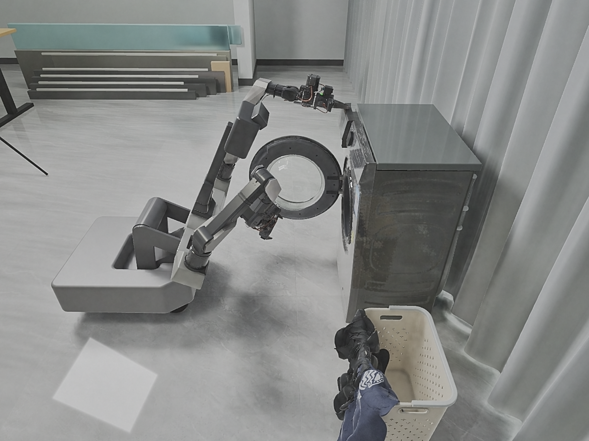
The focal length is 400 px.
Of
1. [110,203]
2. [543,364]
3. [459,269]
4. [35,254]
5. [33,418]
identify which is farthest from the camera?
[110,203]

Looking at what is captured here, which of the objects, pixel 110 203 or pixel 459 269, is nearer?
pixel 459 269

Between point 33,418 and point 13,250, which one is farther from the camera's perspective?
point 13,250

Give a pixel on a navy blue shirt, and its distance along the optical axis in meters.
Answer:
(373,383), 1.225 meters

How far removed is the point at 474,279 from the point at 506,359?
33.4cm

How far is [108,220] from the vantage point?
2075 millimetres

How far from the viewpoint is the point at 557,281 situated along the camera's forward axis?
1.14m

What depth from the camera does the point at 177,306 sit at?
1.80 m

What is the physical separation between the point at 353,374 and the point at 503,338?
64.3 cm

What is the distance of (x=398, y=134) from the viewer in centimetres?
156.2

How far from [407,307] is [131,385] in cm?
112.7

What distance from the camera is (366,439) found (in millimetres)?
1222

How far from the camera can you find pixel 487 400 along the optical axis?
5.004 feet

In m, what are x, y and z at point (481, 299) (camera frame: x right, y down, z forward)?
(0.812, 0.345, 1.739)

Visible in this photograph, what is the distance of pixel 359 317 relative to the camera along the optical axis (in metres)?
1.43

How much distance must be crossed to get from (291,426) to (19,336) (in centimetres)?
127.9

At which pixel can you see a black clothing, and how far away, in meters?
(346,388), 1.418 meters

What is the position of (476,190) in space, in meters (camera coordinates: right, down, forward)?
(0.760, -0.126, 1.674)

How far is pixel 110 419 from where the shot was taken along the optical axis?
1487mm
